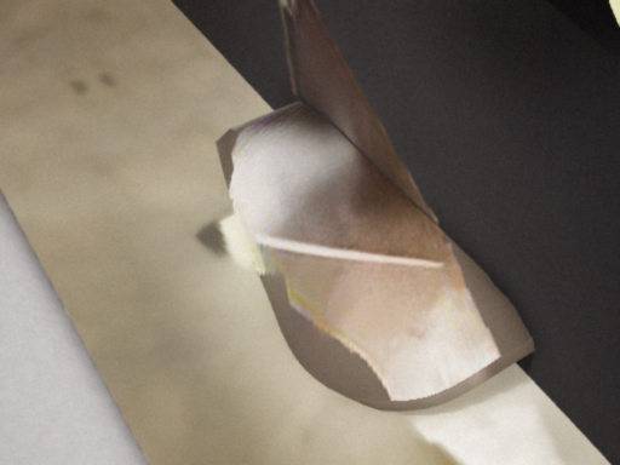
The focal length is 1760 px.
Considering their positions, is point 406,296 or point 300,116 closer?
point 406,296

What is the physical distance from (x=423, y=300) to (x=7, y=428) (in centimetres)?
35.0

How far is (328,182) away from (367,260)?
71 mm

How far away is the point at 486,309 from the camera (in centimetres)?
104.9

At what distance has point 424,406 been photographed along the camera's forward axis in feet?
3.500

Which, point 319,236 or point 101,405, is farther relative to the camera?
point 319,236

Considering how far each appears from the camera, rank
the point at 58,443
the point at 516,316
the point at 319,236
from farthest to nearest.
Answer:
1. the point at 319,236
2. the point at 516,316
3. the point at 58,443

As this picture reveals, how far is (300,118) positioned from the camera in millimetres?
1182

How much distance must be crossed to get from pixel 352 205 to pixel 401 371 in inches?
4.87

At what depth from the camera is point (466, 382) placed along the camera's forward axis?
3.465ft

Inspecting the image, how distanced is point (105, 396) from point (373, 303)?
314mm

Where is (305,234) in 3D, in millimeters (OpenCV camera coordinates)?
(-3, 1, 1139)

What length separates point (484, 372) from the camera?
1.055 metres

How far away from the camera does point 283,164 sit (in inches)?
45.94

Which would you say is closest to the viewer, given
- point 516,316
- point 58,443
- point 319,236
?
point 58,443

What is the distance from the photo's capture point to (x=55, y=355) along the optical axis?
809mm

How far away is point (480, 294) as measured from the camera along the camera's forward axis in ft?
3.456

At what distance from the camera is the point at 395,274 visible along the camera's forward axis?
1.083 meters

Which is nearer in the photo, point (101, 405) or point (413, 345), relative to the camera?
point (101, 405)

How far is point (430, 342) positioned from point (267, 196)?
0.174m

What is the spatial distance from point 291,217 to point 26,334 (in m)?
0.359

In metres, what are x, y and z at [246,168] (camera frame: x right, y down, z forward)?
(-0.043, -0.043, 1.184)

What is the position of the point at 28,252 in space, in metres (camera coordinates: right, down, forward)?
(-0.138, 0.010, 0.862)
